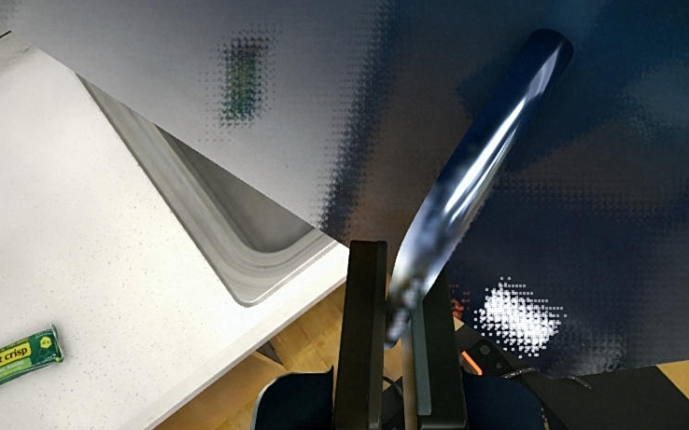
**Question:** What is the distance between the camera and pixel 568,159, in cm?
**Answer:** 8.1

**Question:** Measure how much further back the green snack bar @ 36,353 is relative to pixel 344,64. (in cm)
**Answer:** 65.2

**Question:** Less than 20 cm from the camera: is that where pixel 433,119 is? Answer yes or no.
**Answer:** yes

